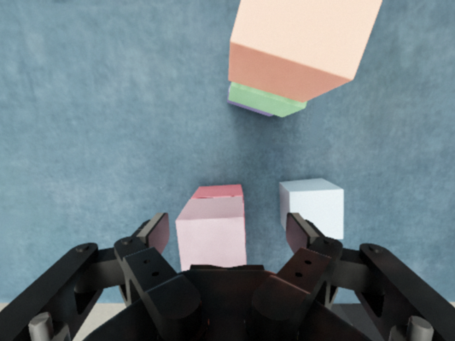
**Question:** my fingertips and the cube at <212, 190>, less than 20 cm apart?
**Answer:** yes

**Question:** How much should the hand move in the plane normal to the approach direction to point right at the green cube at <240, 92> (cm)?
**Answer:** right 1.2 cm, up 10.3 cm

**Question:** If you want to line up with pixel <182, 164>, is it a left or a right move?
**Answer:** left

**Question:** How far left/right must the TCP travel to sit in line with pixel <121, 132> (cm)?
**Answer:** left 17.1 cm

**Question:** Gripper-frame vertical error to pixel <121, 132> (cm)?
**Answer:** up 6.7 cm

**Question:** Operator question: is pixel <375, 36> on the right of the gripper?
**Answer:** yes

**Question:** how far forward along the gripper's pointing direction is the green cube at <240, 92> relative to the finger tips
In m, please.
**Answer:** 0.059 m

